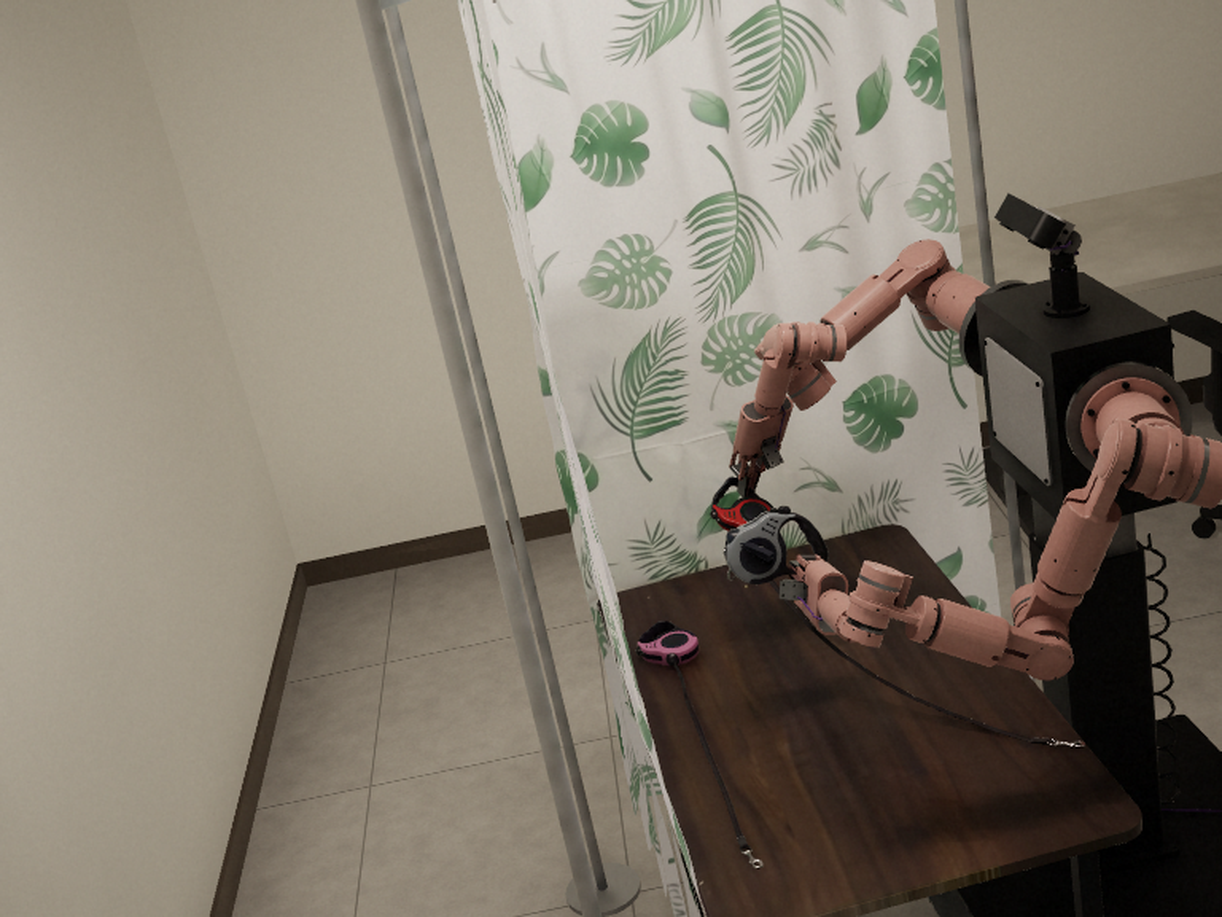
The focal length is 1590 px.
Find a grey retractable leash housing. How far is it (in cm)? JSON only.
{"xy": [748, 550], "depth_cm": 235.8}
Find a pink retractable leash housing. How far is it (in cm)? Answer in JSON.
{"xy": [678, 653], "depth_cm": 266.6}
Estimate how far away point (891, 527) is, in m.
2.985
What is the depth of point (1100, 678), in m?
2.511
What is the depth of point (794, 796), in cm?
228.7
